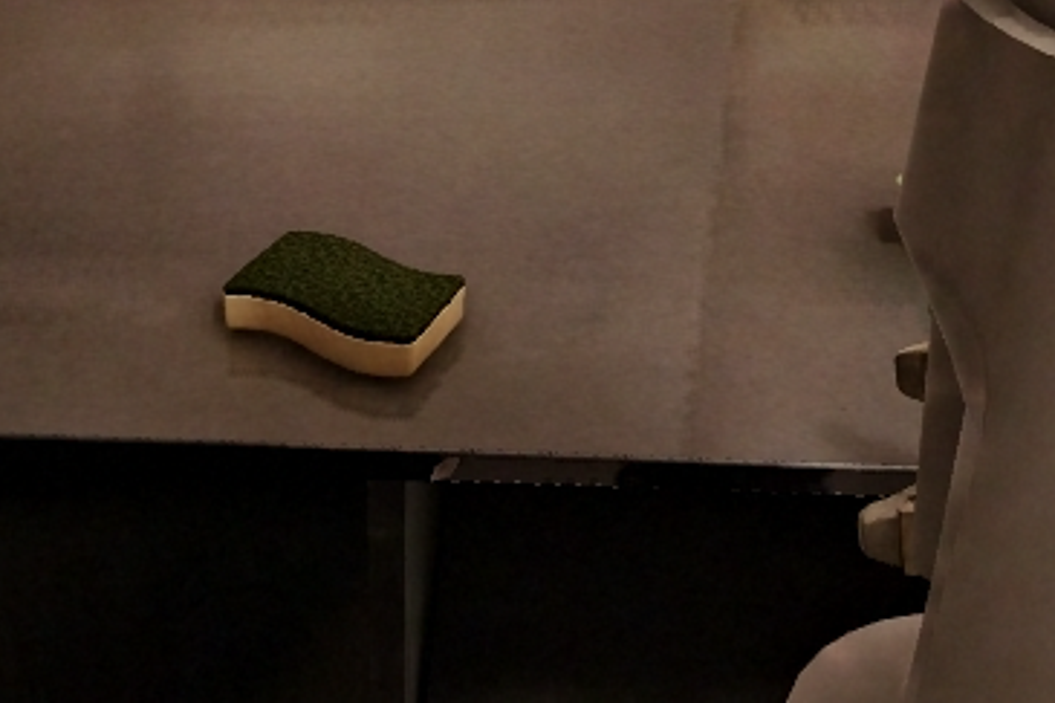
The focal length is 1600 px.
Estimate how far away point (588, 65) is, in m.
1.18
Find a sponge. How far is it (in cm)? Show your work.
Pixel: (304, 290)
Opposite edges: (240, 269), (444, 335)
Apparent span = √((444 - 240)² + (335 - 269)²) = 214 px
Actual span ≈ 11.4 cm
Distance = focal length · actual span / apparent span = 1600 · 11.4 / 214 = 85.2 cm
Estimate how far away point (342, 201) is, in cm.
97.9
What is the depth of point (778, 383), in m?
0.86
